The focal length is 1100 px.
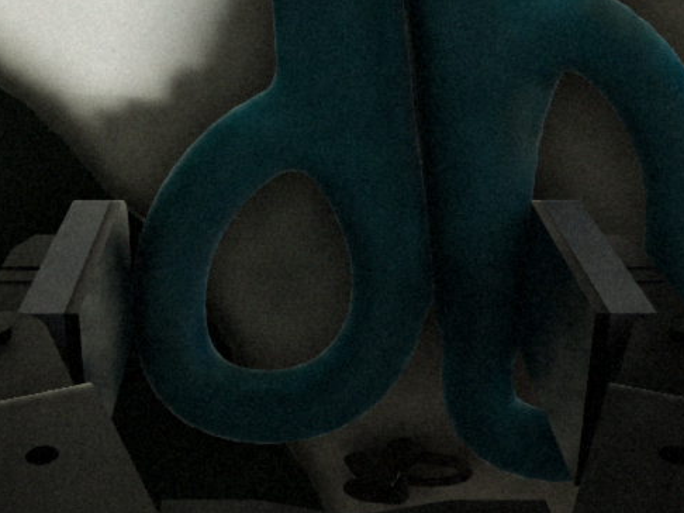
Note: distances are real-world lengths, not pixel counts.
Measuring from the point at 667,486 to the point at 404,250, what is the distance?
0.072 meters

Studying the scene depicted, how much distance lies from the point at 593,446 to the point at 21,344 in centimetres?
5.6

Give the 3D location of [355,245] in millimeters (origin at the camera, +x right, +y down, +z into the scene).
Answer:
(2, -1, 149)

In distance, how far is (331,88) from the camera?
13.9 cm

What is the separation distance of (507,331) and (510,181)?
23 mm

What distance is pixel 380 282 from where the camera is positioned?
151 mm

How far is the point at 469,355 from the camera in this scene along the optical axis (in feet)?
0.513

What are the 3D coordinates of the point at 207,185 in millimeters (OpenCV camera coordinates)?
(-18, -9, 144)

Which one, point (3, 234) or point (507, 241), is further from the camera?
point (3, 234)

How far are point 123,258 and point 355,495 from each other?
69mm

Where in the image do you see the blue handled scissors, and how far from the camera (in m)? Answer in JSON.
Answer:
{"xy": [356, 155], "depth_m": 0.143}

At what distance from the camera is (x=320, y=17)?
0.443ft

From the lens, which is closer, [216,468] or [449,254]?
[449,254]

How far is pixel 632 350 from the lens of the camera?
0.110 meters

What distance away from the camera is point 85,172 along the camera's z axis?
16.9cm

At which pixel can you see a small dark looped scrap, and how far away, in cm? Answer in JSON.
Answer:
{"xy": [401, 448], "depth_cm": 19.0}

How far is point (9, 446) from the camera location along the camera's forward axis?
0.271 feet

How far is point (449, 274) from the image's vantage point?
0.151 m

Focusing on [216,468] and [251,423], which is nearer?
[251,423]
